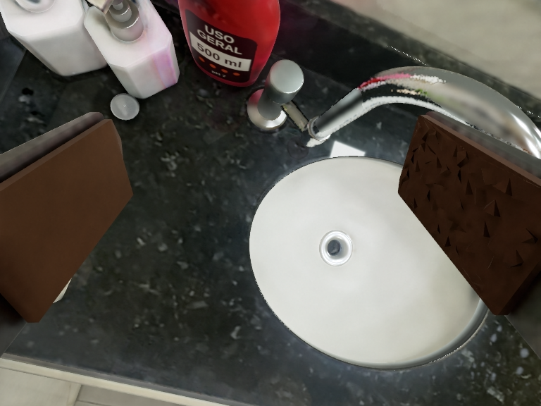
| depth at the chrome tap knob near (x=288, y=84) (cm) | 25.0 |
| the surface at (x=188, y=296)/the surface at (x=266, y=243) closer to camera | surface at (x=188, y=296) |
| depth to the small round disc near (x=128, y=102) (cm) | 29.7 |
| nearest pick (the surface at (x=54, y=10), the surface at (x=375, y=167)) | surface at (x=54, y=10) |
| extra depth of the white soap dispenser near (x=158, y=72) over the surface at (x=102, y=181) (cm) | 19.9 |
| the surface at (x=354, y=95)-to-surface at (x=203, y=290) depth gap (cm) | 11.8 |
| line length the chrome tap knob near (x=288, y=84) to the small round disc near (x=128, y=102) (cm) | 16.8 |
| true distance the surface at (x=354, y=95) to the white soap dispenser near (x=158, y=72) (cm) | 18.9 |
